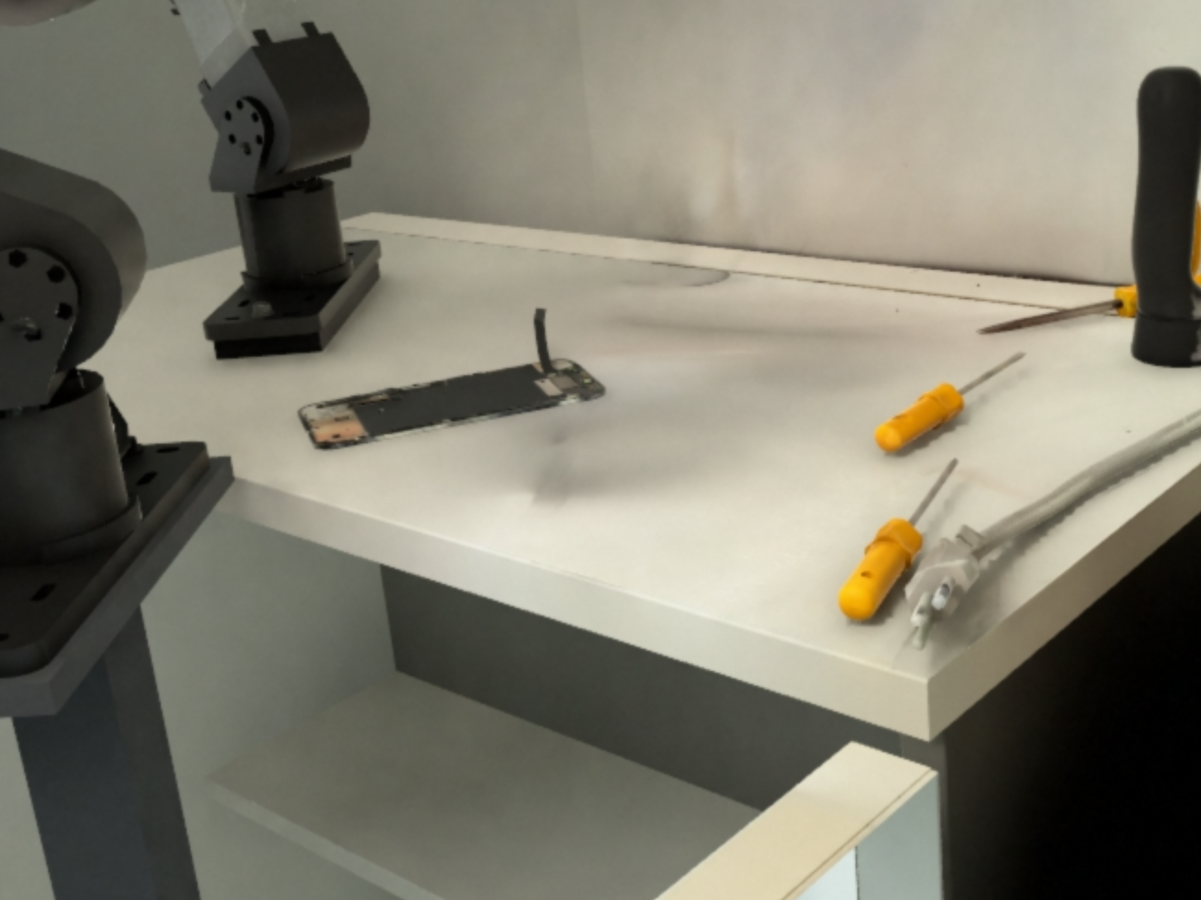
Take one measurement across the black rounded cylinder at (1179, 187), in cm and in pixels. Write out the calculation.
Actual span ≈ 14.3 cm
Edge pixels: (1179, 66), (1179, 367)
Apparent span = 367 − 66 = 301 px
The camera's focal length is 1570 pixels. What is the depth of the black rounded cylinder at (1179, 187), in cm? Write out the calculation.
Depth = focal length × actual span ÷ apparent span = 1570 × 14.3 ÷ 301 = 74.6 cm
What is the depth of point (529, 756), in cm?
124.2
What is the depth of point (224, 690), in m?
1.261
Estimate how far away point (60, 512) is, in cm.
58.4
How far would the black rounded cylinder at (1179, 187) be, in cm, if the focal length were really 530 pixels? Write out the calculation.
Depth = focal length × actual span ÷ apparent span = 530 × 14.3 ÷ 301 = 25.2 cm
